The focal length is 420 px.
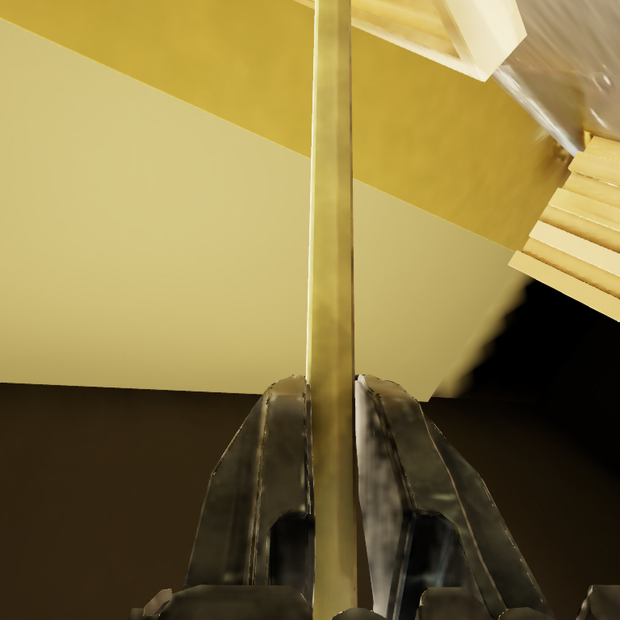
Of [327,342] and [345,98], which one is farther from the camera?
[345,98]

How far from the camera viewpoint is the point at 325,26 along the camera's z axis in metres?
0.123

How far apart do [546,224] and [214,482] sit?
69.8cm

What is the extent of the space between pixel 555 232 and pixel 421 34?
504mm

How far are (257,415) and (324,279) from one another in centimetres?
3.6

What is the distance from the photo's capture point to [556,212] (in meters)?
0.631

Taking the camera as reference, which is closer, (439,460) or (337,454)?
(439,460)

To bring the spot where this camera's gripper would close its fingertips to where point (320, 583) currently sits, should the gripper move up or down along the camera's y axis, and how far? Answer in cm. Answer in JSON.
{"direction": "down", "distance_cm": 3.4}

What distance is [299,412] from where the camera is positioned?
6.9 centimetres

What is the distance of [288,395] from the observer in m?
0.075

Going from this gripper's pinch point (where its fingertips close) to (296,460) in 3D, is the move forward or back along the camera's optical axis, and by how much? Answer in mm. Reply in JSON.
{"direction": "back", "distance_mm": 46}

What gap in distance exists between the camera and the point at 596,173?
0.592 metres

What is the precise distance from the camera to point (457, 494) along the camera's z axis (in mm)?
54

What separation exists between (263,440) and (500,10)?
0.683 ft

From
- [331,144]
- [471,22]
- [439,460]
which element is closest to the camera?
[439,460]

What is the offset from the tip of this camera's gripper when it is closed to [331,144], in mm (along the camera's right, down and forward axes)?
(1, -61, 5)

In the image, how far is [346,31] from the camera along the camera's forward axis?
0.402ft

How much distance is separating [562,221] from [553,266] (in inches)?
2.63

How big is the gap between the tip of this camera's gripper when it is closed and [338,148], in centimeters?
6.0

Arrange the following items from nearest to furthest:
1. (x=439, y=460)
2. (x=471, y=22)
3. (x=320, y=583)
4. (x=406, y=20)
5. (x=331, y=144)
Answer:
1. (x=439, y=460)
2. (x=320, y=583)
3. (x=331, y=144)
4. (x=471, y=22)
5. (x=406, y=20)

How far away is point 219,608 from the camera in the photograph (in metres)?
0.025

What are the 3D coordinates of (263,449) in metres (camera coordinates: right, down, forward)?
(-0.007, 0.020, 0.061)

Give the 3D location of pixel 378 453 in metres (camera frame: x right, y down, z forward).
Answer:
(0.011, 0.024, 0.069)

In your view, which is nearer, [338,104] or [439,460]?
[439,460]

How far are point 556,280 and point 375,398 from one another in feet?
2.132

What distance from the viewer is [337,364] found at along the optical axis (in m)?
0.093

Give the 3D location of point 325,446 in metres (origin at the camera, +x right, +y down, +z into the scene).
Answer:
(0.003, 0.028, 0.088)
